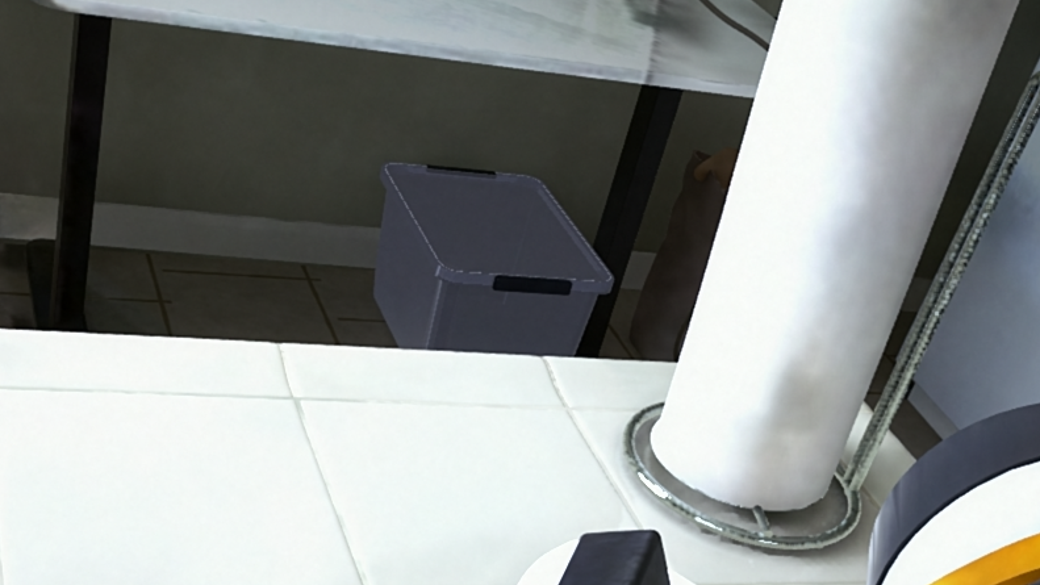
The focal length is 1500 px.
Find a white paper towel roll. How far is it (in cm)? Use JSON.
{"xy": [873, 30], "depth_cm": 62.8}
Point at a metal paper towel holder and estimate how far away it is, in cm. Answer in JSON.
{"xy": [881, 421], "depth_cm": 78.1}
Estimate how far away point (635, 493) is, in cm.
76.6
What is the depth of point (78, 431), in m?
0.697
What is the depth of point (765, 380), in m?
0.723
